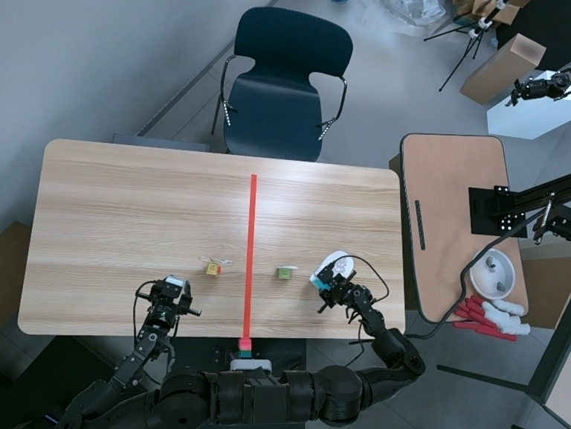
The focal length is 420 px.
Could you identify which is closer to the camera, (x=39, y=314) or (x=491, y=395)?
(x=39, y=314)

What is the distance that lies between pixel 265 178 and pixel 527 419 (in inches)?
78.46

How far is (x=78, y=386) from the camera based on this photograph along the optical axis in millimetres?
1752

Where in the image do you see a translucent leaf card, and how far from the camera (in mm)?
(210, 266), 1284 mm

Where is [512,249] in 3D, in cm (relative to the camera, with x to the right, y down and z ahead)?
(85.2, 13.0, 156.9)

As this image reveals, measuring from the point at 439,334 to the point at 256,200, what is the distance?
1414 millimetres

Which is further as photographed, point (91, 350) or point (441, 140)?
point (91, 350)

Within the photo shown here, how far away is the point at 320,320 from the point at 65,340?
44.80 inches

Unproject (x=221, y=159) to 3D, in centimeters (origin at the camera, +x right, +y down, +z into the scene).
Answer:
(-22.0, -18.9, 142.9)

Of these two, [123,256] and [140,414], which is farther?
[123,256]

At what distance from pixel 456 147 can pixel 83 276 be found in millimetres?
1391

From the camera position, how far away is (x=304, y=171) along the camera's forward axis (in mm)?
1479

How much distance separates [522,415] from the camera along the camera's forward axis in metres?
2.236

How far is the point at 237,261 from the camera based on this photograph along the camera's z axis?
1.366 metres

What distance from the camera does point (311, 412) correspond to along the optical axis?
2.658 feet

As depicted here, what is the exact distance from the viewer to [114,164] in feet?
4.441

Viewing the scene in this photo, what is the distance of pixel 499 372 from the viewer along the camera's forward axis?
226.5cm

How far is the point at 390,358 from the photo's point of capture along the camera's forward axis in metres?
1.049
